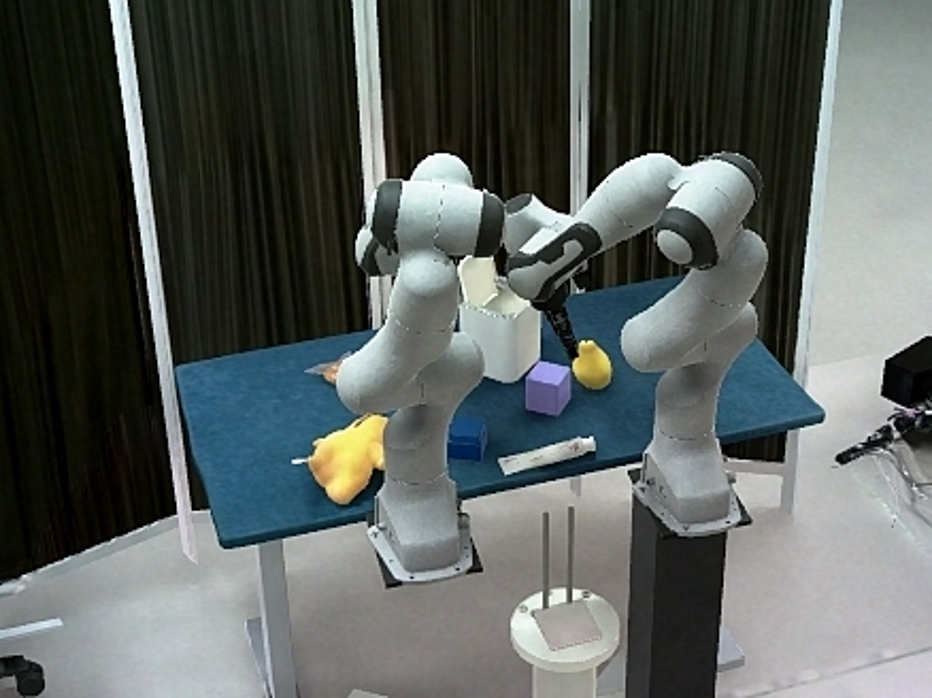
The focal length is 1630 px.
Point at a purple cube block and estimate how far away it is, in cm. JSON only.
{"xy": [545, 384], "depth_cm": 320.8}
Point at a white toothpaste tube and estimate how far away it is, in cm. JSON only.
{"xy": [543, 458], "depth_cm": 308.9}
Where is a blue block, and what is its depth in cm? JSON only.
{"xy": [467, 435], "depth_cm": 308.8}
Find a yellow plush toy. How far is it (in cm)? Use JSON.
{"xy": [333, 456], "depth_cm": 297.6}
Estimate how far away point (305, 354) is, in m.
3.433
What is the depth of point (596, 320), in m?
3.556
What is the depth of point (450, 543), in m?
2.808
